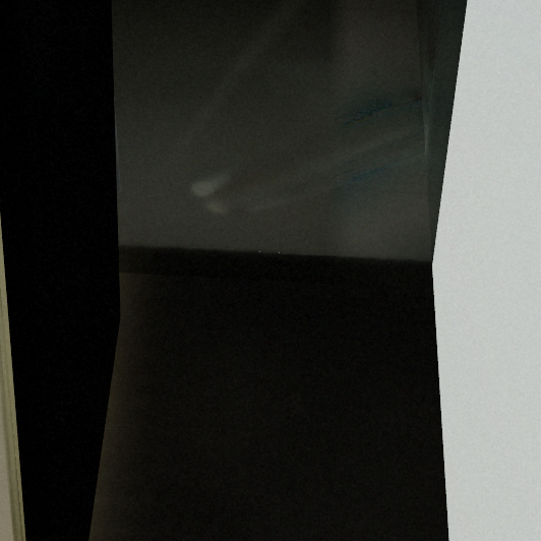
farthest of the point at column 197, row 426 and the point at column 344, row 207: The point at column 344, row 207.
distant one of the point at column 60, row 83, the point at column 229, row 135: The point at column 229, row 135.
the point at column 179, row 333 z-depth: 3.86 meters.
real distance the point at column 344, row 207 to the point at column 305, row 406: 0.67 meters.
